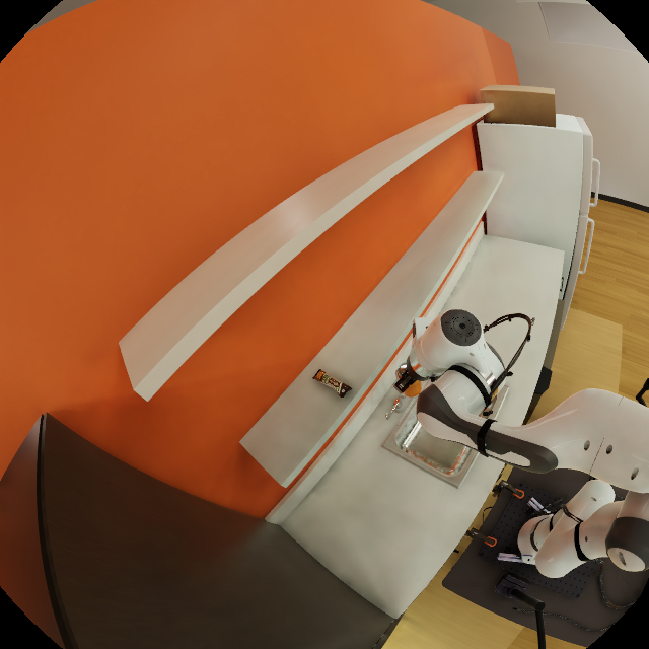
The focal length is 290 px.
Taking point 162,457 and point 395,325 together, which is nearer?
point 162,457

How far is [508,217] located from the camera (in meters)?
1.57

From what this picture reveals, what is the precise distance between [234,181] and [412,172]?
74.4 cm

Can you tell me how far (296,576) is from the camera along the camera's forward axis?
584 millimetres

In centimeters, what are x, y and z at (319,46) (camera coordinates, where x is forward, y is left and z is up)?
(52.3, 1.2, 76.1)

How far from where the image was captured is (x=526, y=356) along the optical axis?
1.07 meters

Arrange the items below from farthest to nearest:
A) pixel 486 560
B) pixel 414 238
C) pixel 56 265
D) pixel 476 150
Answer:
pixel 476 150 → pixel 414 238 → pixel 486 560 → pixel 56 265

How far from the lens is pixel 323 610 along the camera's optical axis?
456 mm

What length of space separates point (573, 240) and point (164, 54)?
215.1 centimetres

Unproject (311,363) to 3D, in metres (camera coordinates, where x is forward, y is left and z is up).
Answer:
(0.845, 0.038, -0.116)

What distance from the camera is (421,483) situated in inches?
35.91

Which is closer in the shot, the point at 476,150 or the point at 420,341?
the point at 420,341

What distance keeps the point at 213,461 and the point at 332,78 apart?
1108 mm

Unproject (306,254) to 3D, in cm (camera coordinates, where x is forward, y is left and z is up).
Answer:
(72.6, 4.6, 18.2)

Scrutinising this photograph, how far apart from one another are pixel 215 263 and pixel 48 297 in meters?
0.33

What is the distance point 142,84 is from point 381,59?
2.645 feet

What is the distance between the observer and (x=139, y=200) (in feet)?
1.33

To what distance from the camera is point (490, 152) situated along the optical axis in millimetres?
1335

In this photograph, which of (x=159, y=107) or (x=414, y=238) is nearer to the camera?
(x=159, y=107)

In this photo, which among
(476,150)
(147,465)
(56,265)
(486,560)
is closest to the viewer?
(56,265)

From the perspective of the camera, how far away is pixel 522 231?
5.113 ft

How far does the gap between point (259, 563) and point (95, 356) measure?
24.16 inches

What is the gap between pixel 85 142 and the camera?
0.29m
